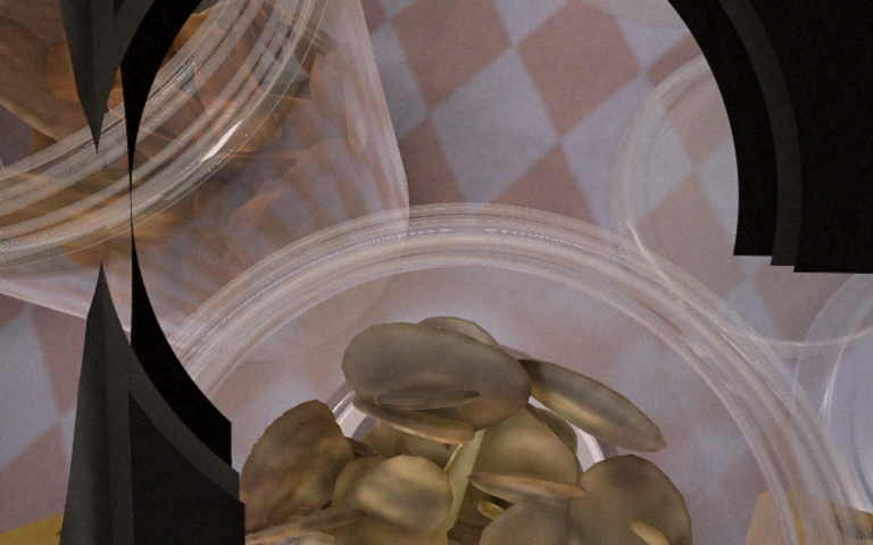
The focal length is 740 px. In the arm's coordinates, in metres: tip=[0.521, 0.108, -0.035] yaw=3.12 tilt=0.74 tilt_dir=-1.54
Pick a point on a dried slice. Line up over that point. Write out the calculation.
Dried slice: pixel (406, 495)
Going straight down, the gripper lands at: (466, 487)
Offset right in the picture ~ -0.010 m
Offset up in the picture ~ 0.001 m
Picture right, in the arm's axes = (cos(yaw), sin(yaw)) = (cos(3.12), sin(3.12)) = (-1.000, 0.022)
Picture up, in the arm's axes = (-sin(yaw), cos(yaw)) = (-0.022, -1.000)
Move = offset right * picture right + offset up * picture up = -0.010 * (-1.000, 0.022) + 0.001 * (-0.022, -1.000) = (0.010, -0.001) m
Target = tip + move = (0.521, 0.108) + (0.010, -0.001) = (0.531, 0.107) m
Length of the move = sqrt(0.010**2 + (-0.001)**2) = 0.010 m
Lined up already (within 0.02 m)? 0.010 < 0.02, so yes
